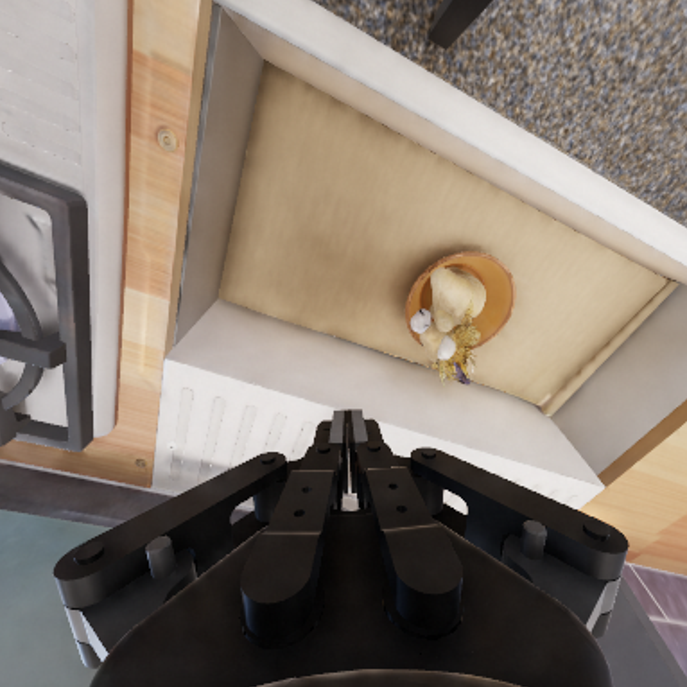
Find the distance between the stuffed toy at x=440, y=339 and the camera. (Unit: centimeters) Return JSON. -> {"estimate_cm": 23.0}
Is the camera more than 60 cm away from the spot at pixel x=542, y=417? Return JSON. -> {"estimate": false}
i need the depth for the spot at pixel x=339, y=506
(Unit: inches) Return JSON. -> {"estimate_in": 4.3}
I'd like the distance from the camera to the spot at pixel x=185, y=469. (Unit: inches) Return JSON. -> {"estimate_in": 8.7}
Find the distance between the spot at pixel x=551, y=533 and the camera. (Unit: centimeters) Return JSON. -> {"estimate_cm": 6.9}
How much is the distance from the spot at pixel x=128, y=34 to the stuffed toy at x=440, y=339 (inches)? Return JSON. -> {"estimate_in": 7.9}
